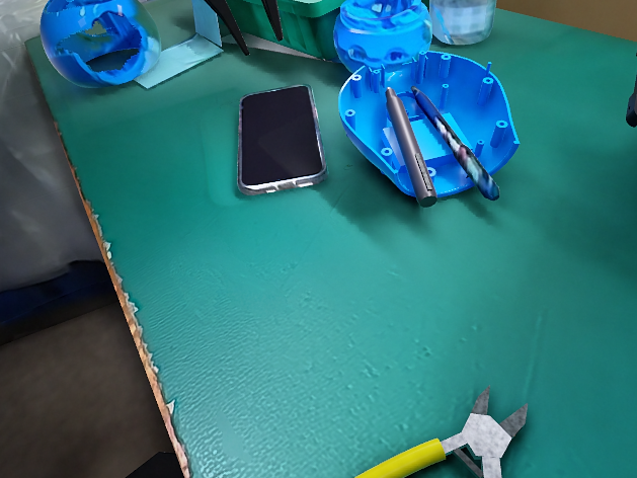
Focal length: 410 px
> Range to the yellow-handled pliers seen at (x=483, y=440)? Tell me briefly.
Close to 20.1 cm.
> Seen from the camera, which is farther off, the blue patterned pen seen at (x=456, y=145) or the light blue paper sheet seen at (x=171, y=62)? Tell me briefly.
The light blue paper sheet sits farther back.
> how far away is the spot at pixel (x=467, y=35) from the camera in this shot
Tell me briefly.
Approximately 49.5 cm.
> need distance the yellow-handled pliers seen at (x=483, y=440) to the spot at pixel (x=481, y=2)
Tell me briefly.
The distance is about 46.5 cm.
